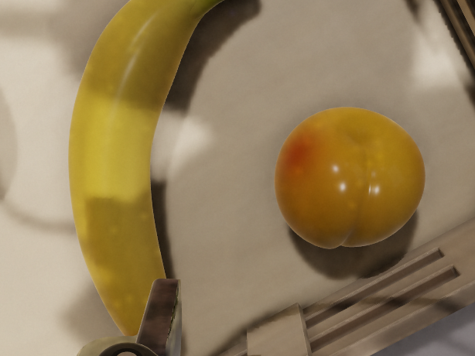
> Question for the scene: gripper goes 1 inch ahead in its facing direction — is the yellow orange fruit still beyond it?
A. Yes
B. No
A
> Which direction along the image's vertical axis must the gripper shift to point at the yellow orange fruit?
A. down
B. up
B
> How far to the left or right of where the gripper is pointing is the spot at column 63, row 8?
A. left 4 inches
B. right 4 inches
A
